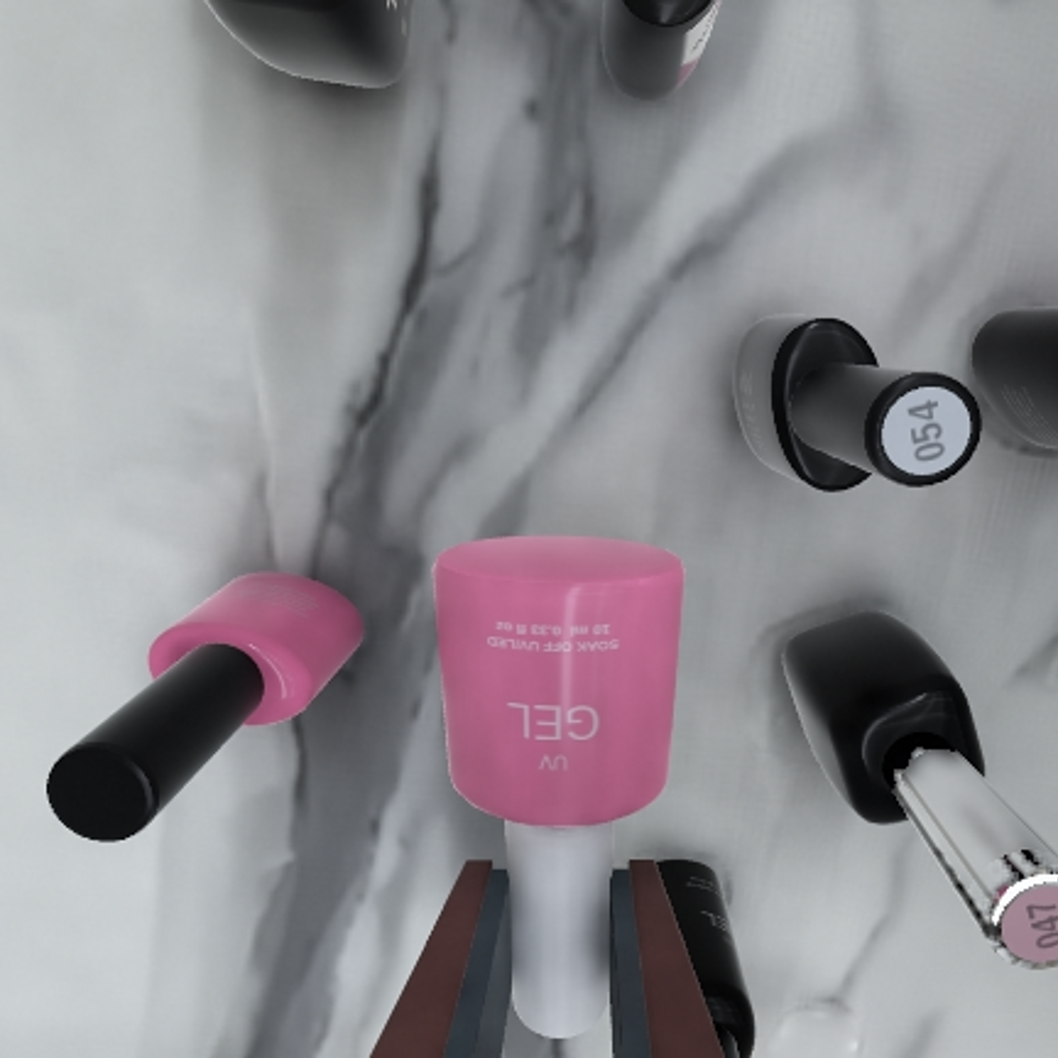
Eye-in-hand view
Report the depth value at the black angular bottle seen at (846, 664).
1. 16.2 centimeters
2. 8.7 centimeters
3. 2.5 centimeters
4. 4.7 centimeters
Answer: 1. 16.2 centimeters
Does the black bottle seen at (1044, 397) or the pink bottle seen at (552, 755) sit farther from the camera?
1. the pink bottle
2. the black bottle
Answer: 2. the black bottle
What is the direct line distance between the black angular bottle seen at (846, 664) and the black bottle seen at (1044, 397)?
1. 4.4 centimeters
2. 6.5 centimeters
Answer: 2. 6.5 centimeters
Estimate the pink bottle seen at (552, 755)'s real width, not how big it looks in the image.
1. 6.6 centimeters
2. 3.2 centimeters
Answer: 2. 3.2 centimeters
